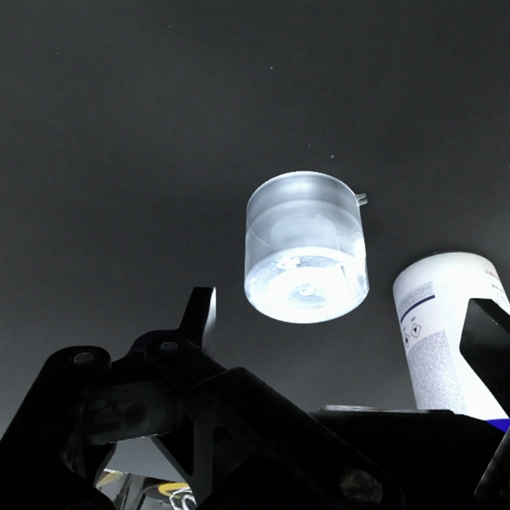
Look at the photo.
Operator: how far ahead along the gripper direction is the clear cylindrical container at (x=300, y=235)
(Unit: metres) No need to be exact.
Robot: 0.03 metres
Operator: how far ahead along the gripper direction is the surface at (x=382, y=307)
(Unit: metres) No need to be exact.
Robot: 0.12 metres
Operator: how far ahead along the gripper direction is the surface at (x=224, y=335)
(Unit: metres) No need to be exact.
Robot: 0.15 metres
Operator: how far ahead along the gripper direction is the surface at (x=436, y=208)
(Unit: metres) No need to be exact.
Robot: 0.08 metres
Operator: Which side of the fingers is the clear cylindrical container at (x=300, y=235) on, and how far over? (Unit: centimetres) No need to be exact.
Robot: Left by 1 centimetre
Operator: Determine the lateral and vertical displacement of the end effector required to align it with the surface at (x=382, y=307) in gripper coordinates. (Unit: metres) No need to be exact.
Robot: Right by 0.06 metres, down by 0.06 metres
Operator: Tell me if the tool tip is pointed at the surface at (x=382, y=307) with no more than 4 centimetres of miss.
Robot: No
